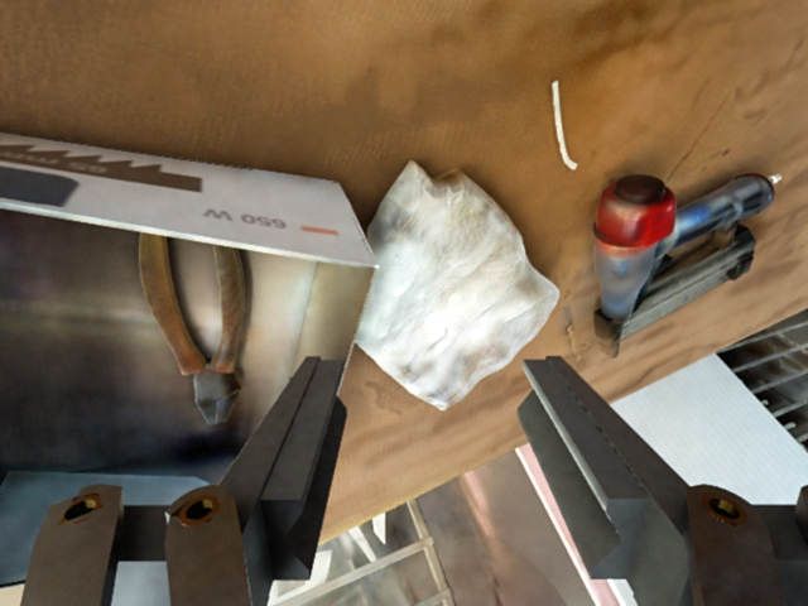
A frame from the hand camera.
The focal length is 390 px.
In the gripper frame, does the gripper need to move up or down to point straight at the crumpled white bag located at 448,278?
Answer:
down
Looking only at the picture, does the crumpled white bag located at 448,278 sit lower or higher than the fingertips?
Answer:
higher
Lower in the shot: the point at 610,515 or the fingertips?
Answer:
the point at 610,515
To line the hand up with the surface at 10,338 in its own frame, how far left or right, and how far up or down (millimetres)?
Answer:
left: 240 mm, then down: 28 mm
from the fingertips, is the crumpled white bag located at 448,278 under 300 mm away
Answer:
yes
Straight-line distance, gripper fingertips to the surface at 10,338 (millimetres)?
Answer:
259 mm
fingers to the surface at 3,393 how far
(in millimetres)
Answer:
287 mm
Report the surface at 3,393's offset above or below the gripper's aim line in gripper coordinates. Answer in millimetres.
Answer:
down: 67 mm
